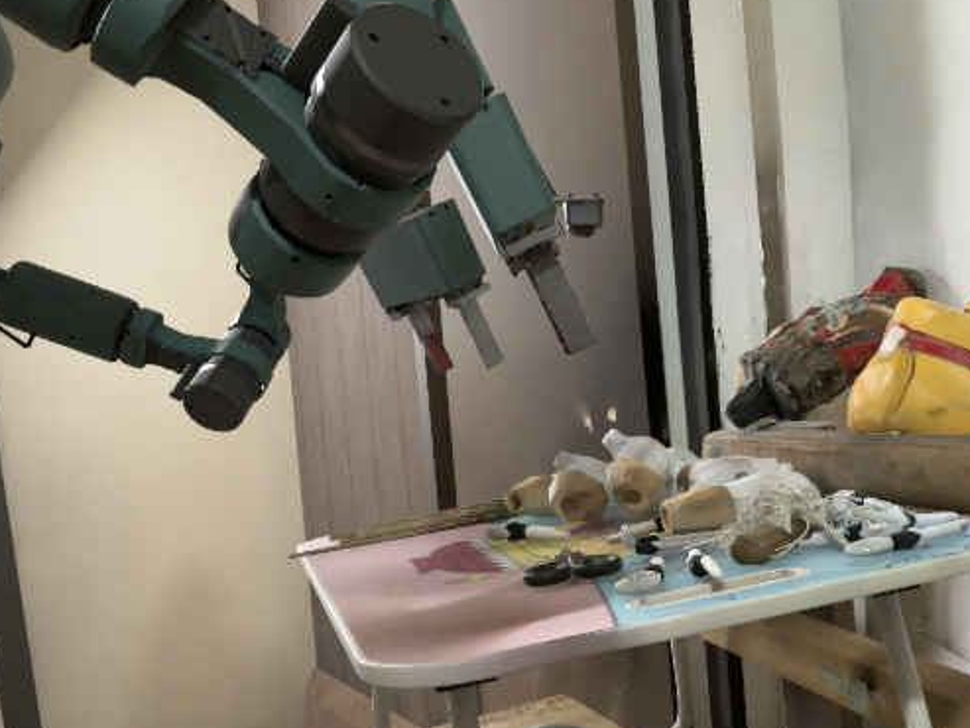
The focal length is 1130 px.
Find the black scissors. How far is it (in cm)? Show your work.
Location: (561, 573)
Endpoints: (523, 571), (619, 554)
Size in pixels = √((619 − 523)² + (571 − 554)²) = 97 px
Actual size ≈ 6.1 cm
Distance = focal length × actual size / size in pixels = 1130 × 6.1 / 97 = 71.1 cm
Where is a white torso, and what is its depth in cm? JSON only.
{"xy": [630, 471], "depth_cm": 94.6}
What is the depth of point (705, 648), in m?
1.292
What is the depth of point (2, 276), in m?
1.080
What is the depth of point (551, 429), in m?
1.482
